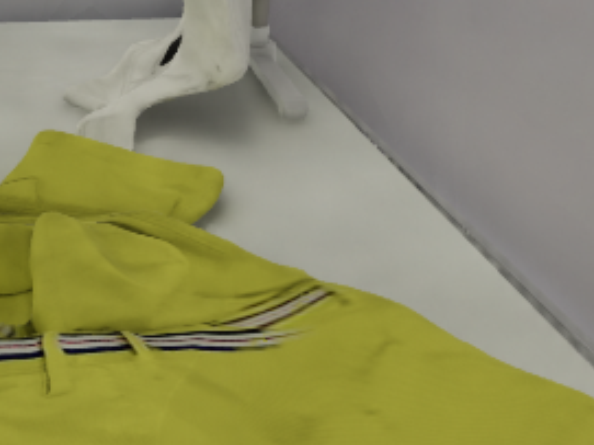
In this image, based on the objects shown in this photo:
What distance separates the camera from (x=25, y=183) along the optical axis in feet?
1.840

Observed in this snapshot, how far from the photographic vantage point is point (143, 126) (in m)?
0.743

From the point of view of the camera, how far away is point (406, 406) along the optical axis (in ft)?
1.194

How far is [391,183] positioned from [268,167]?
0.379 ft

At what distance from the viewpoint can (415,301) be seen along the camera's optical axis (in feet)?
1.803

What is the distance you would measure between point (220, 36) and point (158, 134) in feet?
0.445

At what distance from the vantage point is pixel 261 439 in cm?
33.7

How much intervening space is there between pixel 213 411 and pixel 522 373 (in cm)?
15.7

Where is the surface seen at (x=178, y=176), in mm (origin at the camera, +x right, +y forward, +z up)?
(-103, 598, 39)

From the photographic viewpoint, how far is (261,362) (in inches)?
15.45

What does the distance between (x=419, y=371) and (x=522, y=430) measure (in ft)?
0.174

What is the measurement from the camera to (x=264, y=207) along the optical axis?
634mm

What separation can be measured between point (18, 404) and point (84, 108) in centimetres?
50.5

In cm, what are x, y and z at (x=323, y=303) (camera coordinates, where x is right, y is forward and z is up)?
(1.3, 44.6, -4.9)

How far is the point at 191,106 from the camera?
80.1 cm

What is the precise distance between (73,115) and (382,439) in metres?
0.535

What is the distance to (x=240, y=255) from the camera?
50.1 cm

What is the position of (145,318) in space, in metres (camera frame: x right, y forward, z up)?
(-0.087, 0.398, -0.055)
